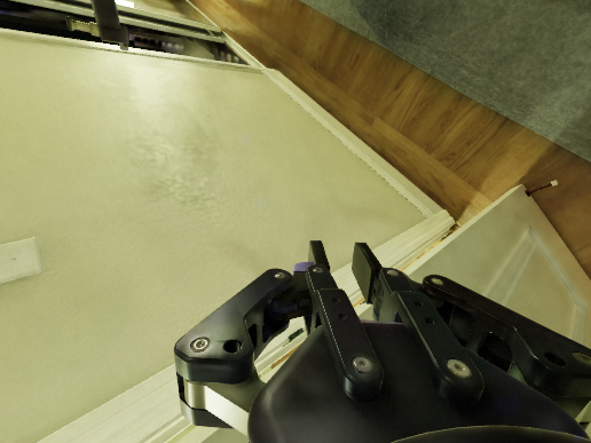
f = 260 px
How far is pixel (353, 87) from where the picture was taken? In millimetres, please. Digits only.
1290
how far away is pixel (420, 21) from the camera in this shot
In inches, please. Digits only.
39.4
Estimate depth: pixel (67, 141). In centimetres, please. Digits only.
65.6
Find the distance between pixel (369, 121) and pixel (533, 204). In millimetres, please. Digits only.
730
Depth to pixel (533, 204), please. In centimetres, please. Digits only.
87.2
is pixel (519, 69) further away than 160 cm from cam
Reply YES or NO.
NO
